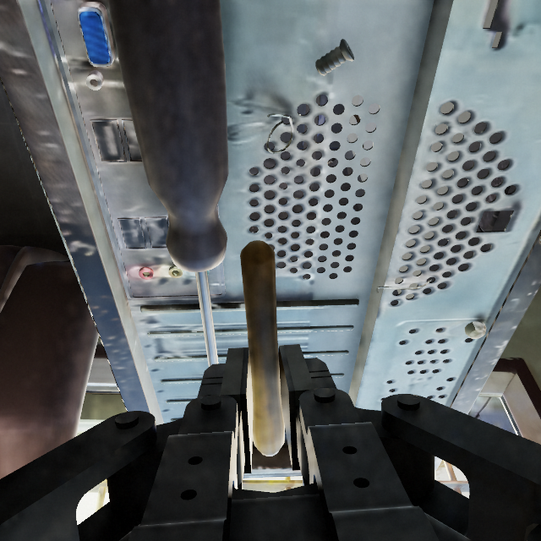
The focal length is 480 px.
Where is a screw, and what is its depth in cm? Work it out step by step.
Location: (338, 51)
Opposite edges: (315, 66), (350, 48)
Apparent size = √((350 − 315)² + (66 − 48)²) = 39 px
Real size ≈ 1.1 cm
Depth = focal length × real size / apparent size = 480 × 1.1 / 39 = 13.5 cm
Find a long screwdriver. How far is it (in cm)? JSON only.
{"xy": [184, 123], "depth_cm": 12.9}
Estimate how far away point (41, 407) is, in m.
0.50
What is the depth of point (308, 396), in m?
0.12
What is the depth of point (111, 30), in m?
0.14
